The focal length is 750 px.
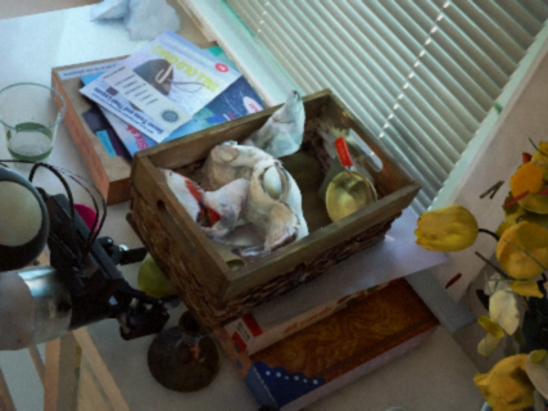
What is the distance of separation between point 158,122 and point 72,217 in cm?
34.8

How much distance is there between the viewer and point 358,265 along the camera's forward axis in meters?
0.984

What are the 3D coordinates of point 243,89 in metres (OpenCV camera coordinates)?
(-0.051, -0.191, 1.234)

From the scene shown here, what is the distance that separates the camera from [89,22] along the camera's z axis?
1.340 m

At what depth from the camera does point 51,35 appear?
4.253ft

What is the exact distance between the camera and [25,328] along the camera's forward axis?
789mm

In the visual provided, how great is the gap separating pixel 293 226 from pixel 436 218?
20.2 centimetres

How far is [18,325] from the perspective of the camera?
783 millimetres

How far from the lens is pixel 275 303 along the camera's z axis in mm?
915

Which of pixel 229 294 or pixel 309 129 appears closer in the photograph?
pixel 229 294

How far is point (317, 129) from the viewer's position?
1038 mm

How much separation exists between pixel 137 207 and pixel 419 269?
0.378 meters

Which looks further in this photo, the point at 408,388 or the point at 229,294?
the point at 408,388

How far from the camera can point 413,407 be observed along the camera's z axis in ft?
3.283

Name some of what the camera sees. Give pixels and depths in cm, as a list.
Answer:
- lilac picture book (184,82): 120.5 cm
- clear cup (36,105): 108.3 cm

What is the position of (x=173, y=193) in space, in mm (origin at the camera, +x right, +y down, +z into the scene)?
(-113, -14, 851)

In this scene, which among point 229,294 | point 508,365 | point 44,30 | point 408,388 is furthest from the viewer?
point 44,30

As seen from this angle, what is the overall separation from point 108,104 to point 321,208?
14.52 inches
